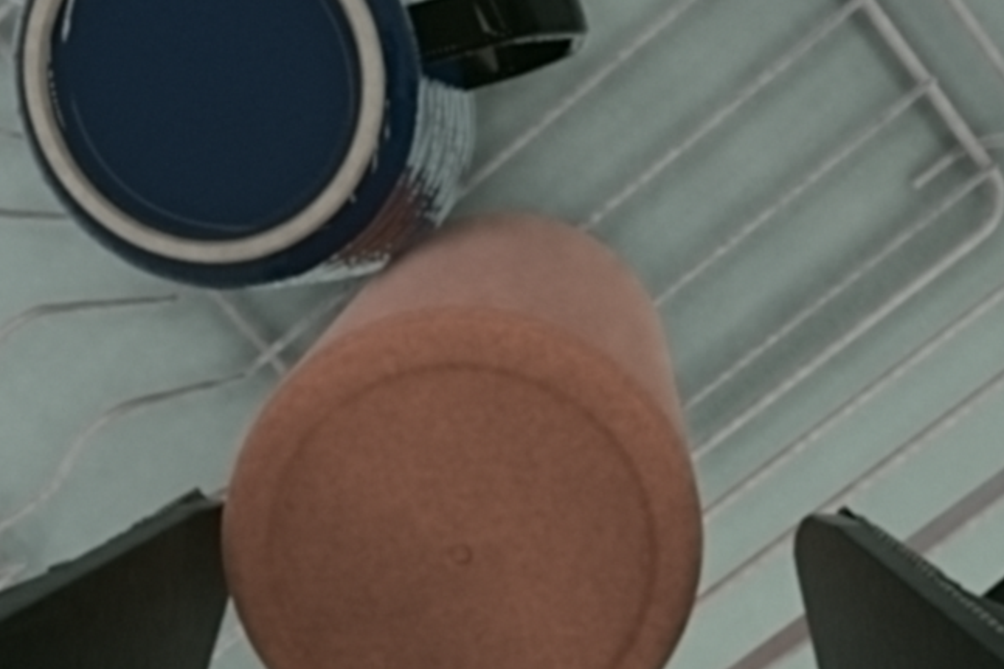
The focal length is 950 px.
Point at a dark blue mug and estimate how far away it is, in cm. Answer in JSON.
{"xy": [323, 101], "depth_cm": 18.5}
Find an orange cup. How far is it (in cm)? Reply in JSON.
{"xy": [508, 589], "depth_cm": 12.7}
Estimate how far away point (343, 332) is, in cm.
12.7
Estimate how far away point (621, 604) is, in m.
0.127
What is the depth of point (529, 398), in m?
0.123
